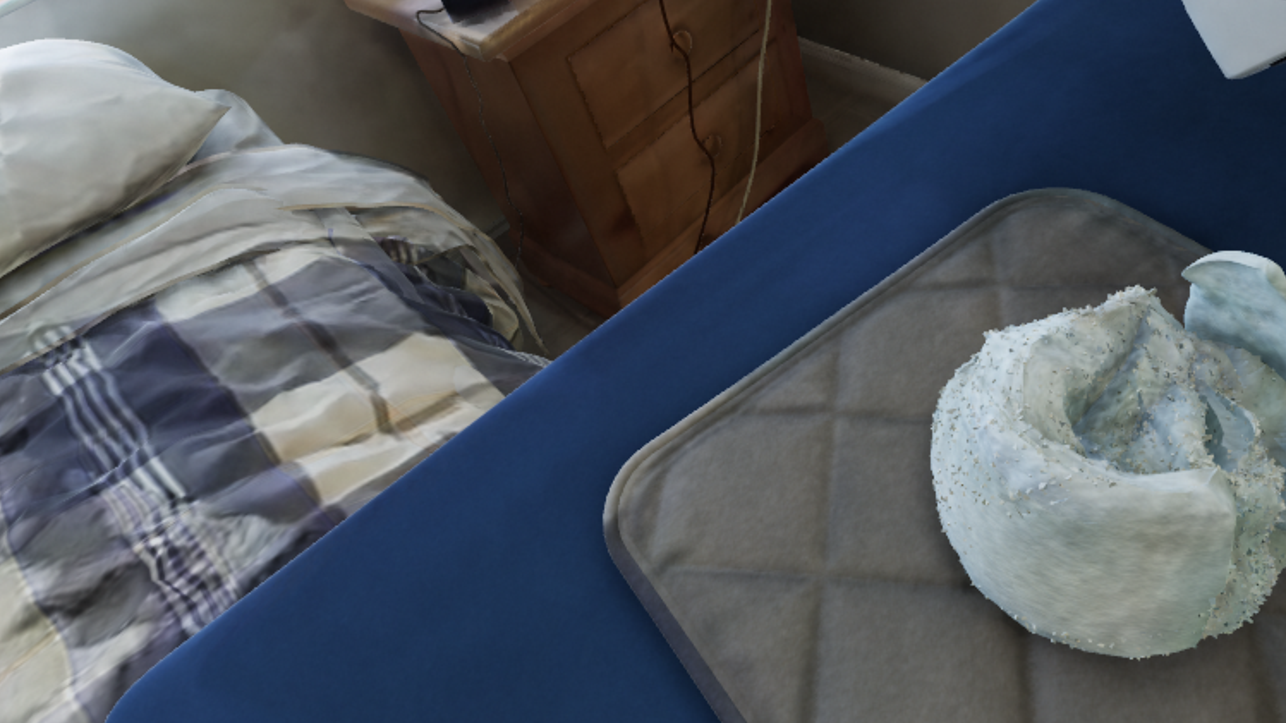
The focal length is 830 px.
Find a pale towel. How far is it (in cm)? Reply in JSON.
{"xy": [1140, 466], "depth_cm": 16.6}
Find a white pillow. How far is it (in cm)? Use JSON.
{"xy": [18, 155], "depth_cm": 77.3}
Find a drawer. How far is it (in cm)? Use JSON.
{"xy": [672, 182], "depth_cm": 144.5}
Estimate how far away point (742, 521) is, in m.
0.250
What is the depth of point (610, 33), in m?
1.228
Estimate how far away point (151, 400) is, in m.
0.635
